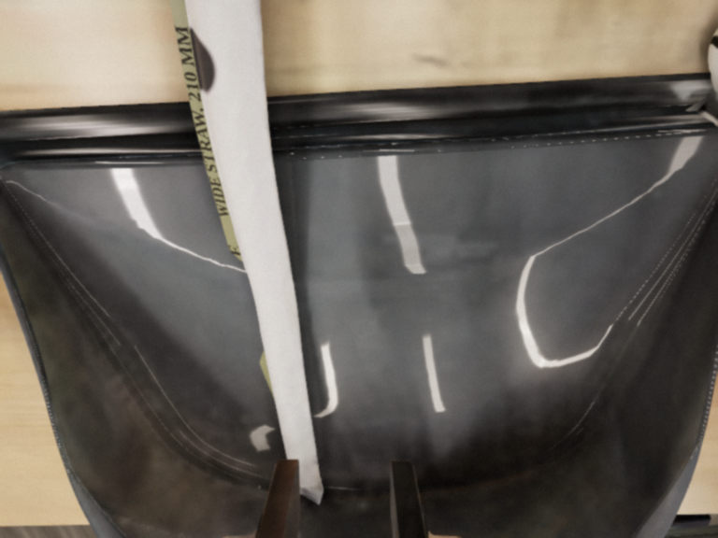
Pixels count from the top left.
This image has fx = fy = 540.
Q: Give me the depth of the white paper wrapped straw @ x=250, y=212. In meters, please.
A: 0.152m.
Q: Depth reading at the spot at x=312, y=314, in meters?
A: 0.198m.
Q: Would the spot at x=593, y=412 be farther from the viewpoint than the spot at x=265, y=534? Yes or no?
A: Yes.
